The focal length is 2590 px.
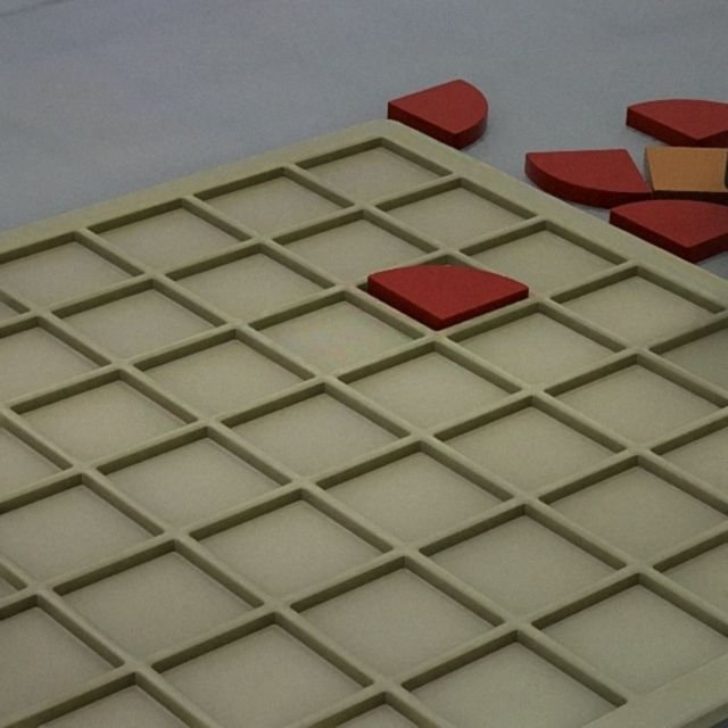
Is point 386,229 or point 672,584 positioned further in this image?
point 386,229

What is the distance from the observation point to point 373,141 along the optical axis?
1.999ft

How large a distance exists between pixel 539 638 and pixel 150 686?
65 mm

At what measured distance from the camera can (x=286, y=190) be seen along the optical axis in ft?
1.931

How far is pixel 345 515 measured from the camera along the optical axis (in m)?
0.463

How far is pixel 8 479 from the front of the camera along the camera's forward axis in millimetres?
476

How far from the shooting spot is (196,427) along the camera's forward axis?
0.489 m

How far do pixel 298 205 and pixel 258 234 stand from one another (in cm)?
2.3

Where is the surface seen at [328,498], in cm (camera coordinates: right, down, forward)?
(-0.6, 2.4, 46.8)

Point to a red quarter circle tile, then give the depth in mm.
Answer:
(573, 175), 595 mm

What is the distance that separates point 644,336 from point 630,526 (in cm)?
7.4

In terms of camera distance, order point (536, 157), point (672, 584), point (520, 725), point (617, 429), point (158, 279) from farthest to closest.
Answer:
point (536, 157), point (158, 279), point (617, 429), point (672, 584), point (520, 725)

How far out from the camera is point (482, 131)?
0.624m

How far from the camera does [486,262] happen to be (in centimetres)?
56.0

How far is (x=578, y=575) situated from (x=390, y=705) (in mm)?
52

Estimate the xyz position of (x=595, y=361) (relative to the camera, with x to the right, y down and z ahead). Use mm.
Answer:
(47, -1, 522)

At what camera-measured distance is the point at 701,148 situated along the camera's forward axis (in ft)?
2.002

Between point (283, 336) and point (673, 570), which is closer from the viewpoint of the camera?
point (673, 570)
